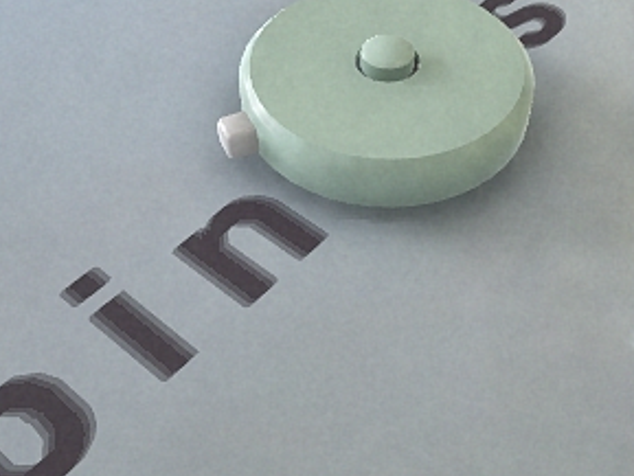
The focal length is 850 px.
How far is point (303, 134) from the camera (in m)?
0.133
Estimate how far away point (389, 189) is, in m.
0.133
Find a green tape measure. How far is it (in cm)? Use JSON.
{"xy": [413, 126], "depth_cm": 13.5}
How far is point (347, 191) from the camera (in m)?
0.134
